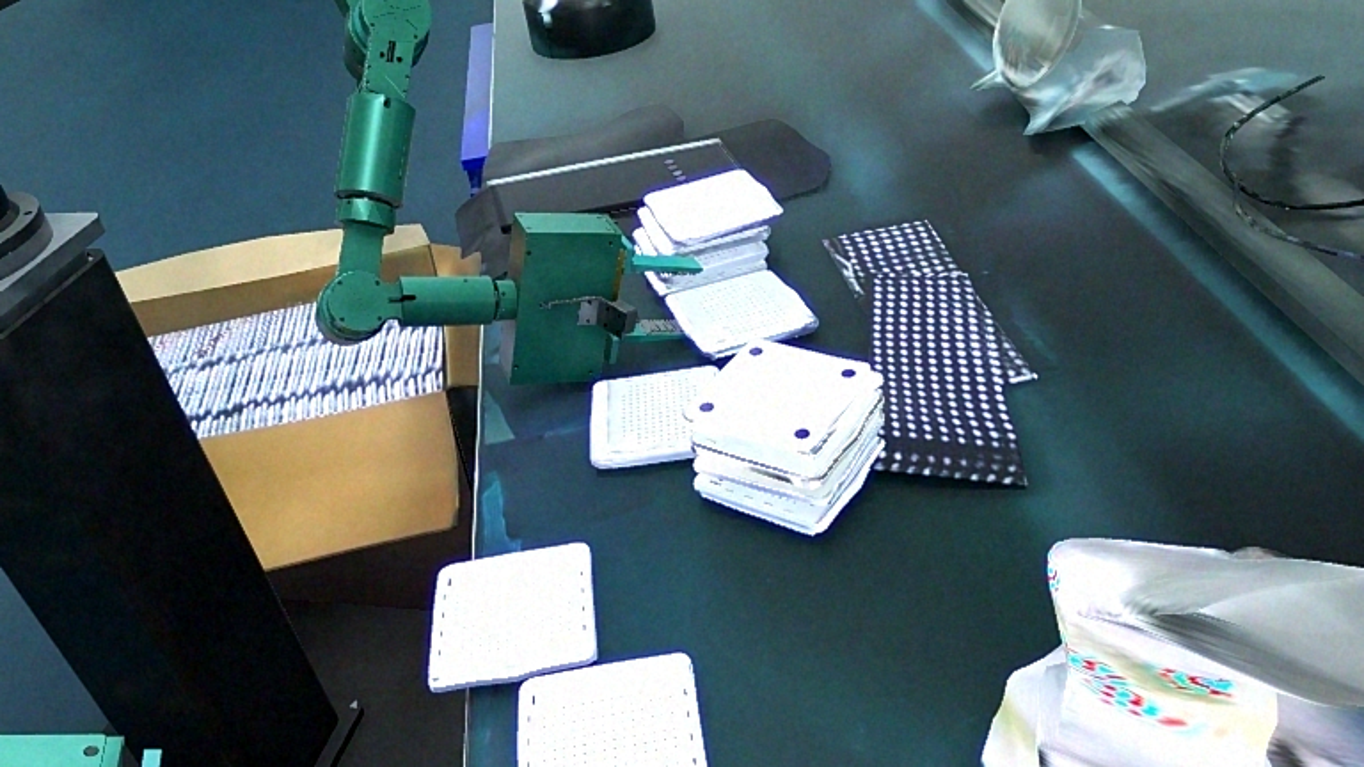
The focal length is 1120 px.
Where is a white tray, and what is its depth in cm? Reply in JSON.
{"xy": [588, 680], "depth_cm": 74.9}
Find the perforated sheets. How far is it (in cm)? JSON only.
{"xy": [961, 347], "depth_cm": 102.1}
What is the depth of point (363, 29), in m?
1.01
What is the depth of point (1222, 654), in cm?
49.0
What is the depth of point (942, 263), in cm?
114.5
